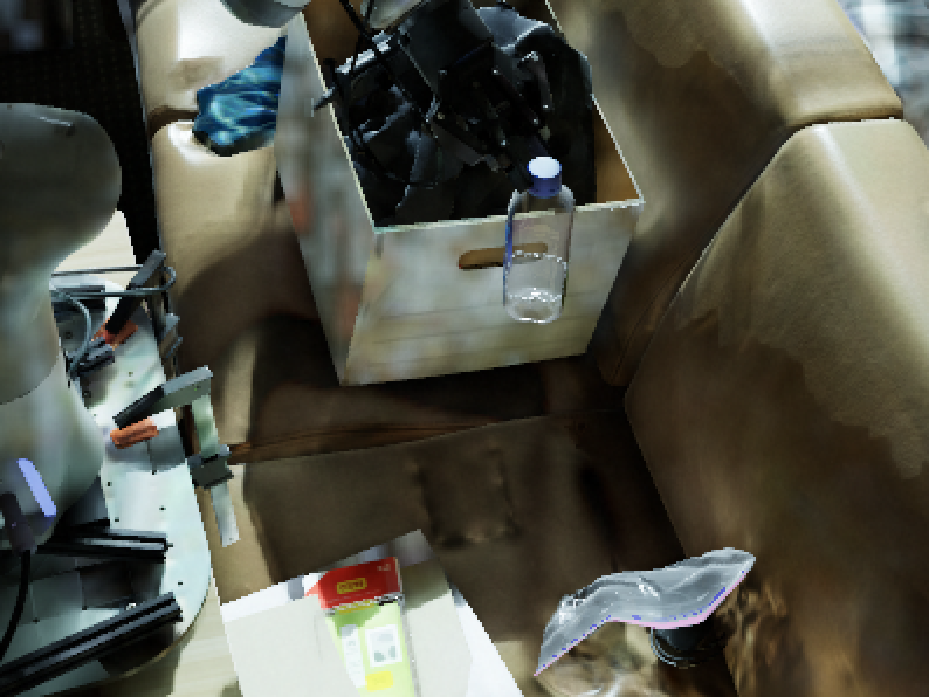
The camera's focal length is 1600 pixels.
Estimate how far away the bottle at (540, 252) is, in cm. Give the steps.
Actual size: about 5.7 cm
Endpoints: (505, 249), (568, 255)
Apparent size = sqrt((568 - 505)^2 + (255 - 249)^2) = 63 px
Depth = focal length * actual size / apparent size = 1600 * 5.7 / 63 = 144.8 cm
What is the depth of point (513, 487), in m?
1.787
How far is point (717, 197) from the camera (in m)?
1.713
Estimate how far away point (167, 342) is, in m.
1.641
